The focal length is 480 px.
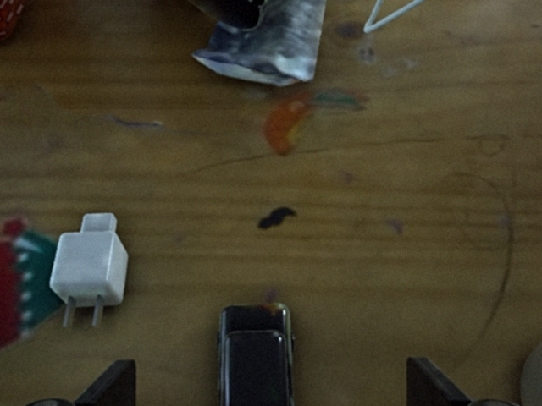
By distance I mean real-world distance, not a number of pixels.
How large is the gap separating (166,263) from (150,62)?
15.1 cm

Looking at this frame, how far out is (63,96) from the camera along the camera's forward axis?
0.30 m

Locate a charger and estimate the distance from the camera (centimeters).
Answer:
(81, 254), 21.3 centimeters

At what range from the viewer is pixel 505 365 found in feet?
0.70

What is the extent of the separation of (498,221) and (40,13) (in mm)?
337

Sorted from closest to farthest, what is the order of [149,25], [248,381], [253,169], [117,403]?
[117,403] < [248,381] < [253,169] < [149,25]

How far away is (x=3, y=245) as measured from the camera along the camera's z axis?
0.803 feet

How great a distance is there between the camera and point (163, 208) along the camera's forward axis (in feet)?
0.84

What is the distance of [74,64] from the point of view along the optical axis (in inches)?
12.52

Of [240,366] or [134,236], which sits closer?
[240,366]

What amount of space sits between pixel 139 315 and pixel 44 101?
161 millimetres

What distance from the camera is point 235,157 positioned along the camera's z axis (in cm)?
27.6

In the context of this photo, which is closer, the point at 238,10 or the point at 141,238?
the point at 141,238

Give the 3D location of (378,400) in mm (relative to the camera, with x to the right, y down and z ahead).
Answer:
(46, 85, 205)

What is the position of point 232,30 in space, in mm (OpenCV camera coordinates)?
(-26, -117, 323)

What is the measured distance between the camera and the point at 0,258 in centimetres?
24.1

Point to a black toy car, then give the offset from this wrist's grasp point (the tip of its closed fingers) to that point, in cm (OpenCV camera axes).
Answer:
(264,357), offset (-0.3, 0.4, 3.5)

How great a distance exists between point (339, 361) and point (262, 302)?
0.04 m

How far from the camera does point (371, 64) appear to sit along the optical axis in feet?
1.04
